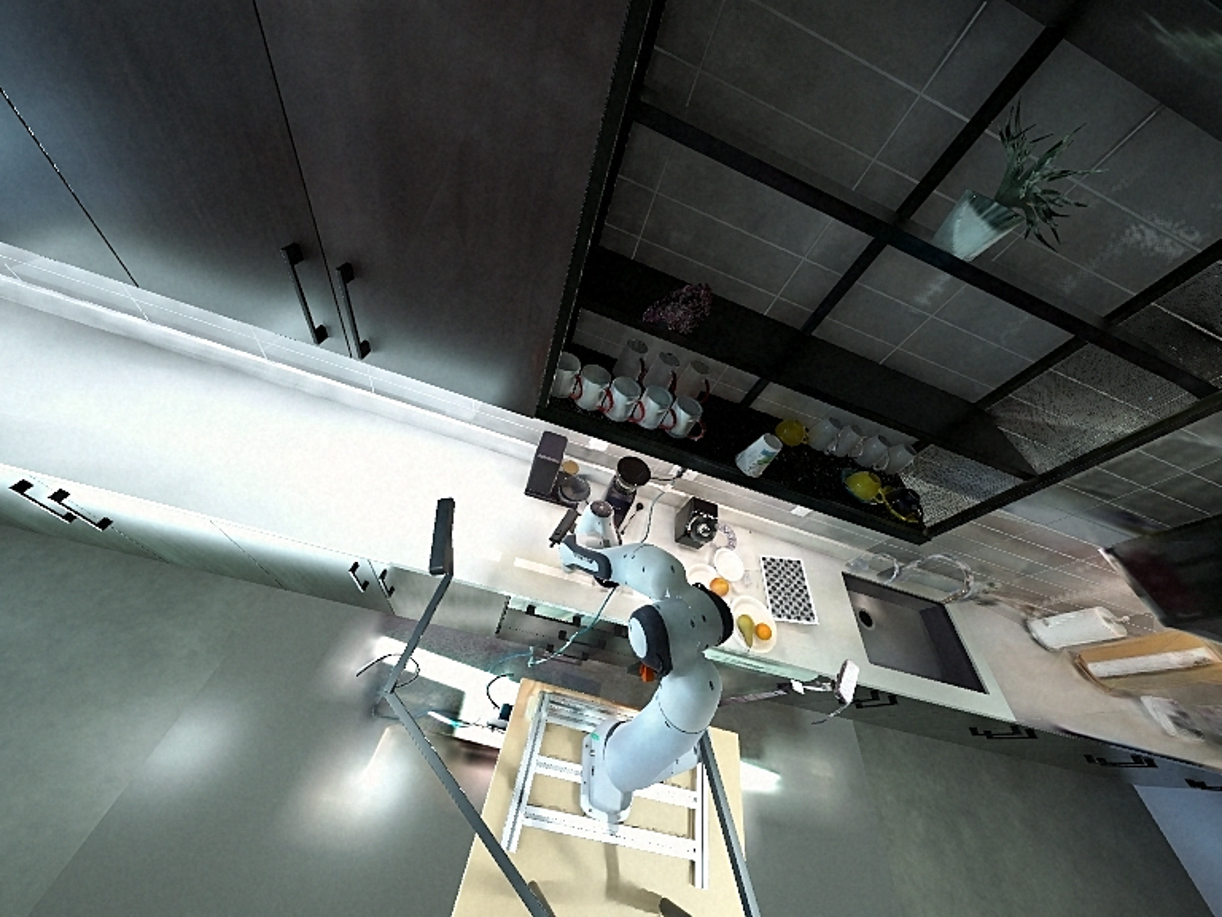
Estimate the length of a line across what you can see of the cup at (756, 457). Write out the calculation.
Actual size ≈ 13.0 cm
Endpoints: (743, 471), (776, 438)
Size in the image = sqrt((776 - 743)^2 + (471 - 438)^2) = 47 px
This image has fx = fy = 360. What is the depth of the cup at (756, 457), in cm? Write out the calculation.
Distance = focal length * actual size / size in the image = 360 * 13.0 / 47 = 99.6 cm
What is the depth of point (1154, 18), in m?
0.462
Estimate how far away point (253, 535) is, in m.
1.211
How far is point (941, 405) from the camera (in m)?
1.029
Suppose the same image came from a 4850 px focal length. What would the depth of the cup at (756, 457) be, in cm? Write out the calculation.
Distance = focal length * actual size / size in the image = 4850 * 13.0 / 47 = 1341.5 cm
